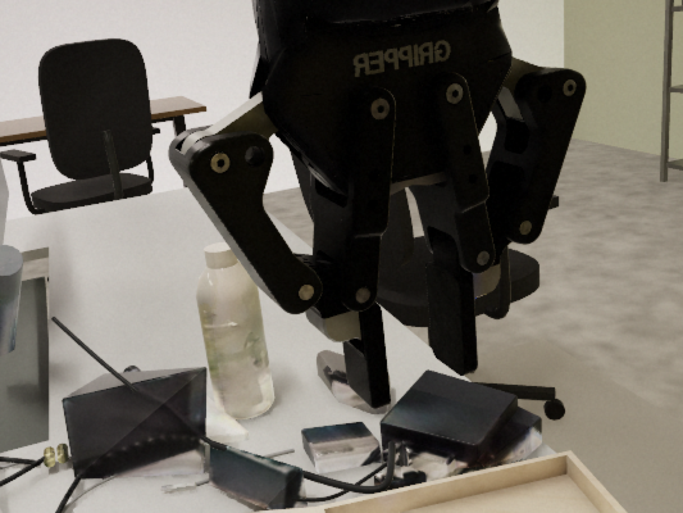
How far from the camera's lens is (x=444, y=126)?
0.23 m

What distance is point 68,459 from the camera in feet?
2.82

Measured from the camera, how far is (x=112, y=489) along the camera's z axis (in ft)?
2.61

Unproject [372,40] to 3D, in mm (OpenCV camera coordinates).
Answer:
(9, -61, 216)

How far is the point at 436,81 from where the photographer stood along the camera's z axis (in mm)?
224

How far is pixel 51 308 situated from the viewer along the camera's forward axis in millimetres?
1329

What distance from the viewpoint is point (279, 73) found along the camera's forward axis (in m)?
0.21

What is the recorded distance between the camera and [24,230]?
187.1 cm

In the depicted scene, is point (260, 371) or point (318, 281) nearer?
point (318, 281)

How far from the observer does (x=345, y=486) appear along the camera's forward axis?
0.70 metres

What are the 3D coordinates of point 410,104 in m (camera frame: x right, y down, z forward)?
(0.021, -0.045, 0.227)

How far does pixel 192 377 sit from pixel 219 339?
3.46 inches

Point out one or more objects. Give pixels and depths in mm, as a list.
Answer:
- black angular box (98, 432): 827 mm
- drinking bottle (247, 398): 891 mm

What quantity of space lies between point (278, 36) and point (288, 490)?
0.57 m

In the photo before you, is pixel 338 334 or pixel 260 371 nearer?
pixel 338 334

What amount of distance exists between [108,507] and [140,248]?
916mm

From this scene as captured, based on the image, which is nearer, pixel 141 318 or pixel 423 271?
pixel 141 318

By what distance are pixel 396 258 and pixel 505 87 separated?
1.49 metres
